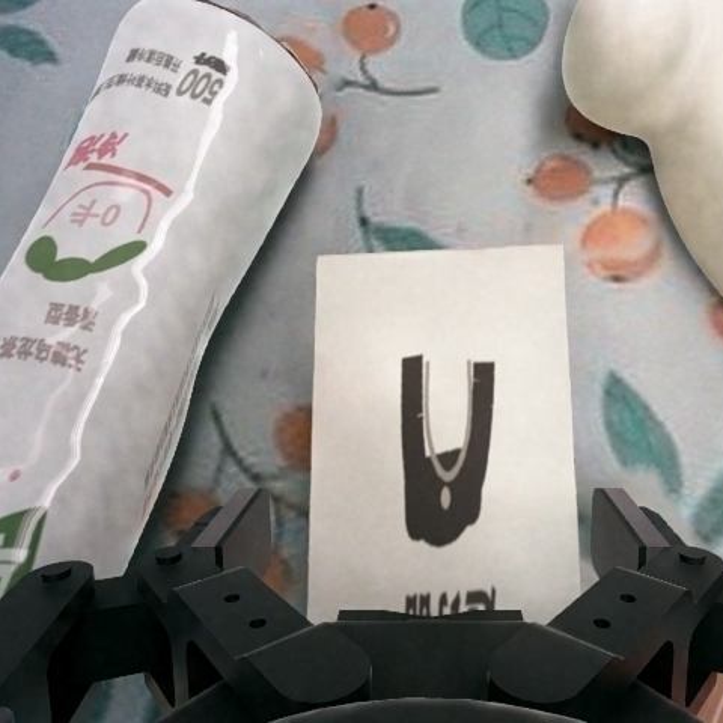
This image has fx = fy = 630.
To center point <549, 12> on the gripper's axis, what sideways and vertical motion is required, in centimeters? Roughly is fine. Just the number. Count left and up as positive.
[-4, 16]
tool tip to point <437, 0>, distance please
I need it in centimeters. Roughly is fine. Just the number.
19
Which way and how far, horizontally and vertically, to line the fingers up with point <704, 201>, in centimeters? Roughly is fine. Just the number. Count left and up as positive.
[-9, 9]
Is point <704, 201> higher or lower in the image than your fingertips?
higher
